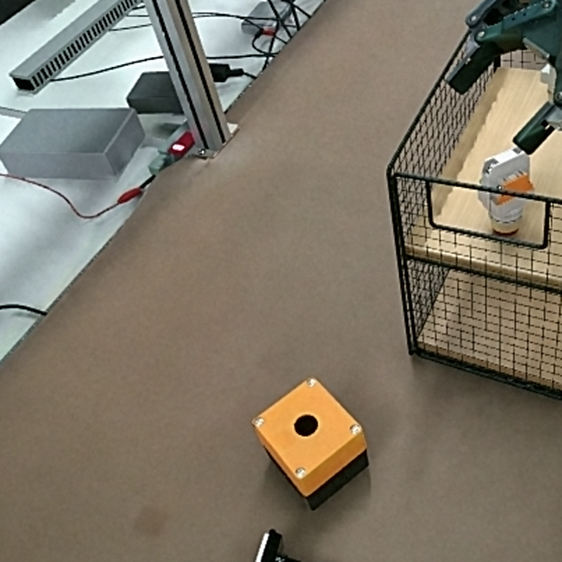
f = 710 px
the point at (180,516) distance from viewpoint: 689 mm
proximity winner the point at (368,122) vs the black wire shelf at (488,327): The black wire shelf at (488,327)
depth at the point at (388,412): 713 mm
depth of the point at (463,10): 1180 mm
